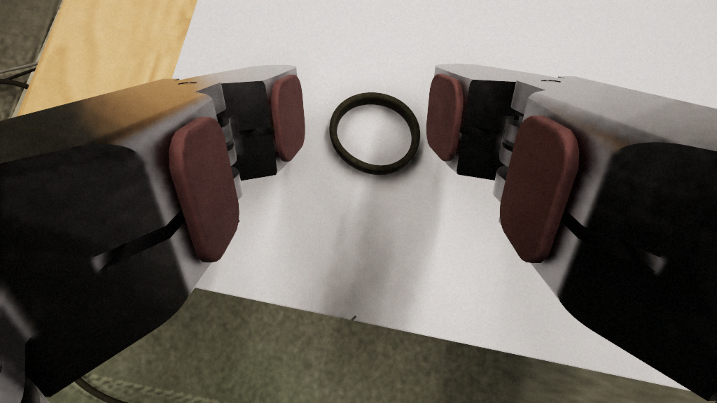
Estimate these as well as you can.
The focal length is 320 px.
quick q: the dark ring at x=347, y=105 farther from cam than point x=641, y=205? Yes or no? Yes
is the camera less than 9 cm away from point x=254, y=36
Yes or no? No
Let me know whether point x=672, y=33 is farther from the camera than 10 cm. Yes or no? Yes
Length of the straight line joining point x=672, y=33 and point x=321, y=117? 20.7 cm
Estimate how far from the lens point x=452, y=15 is. 18.6 cm
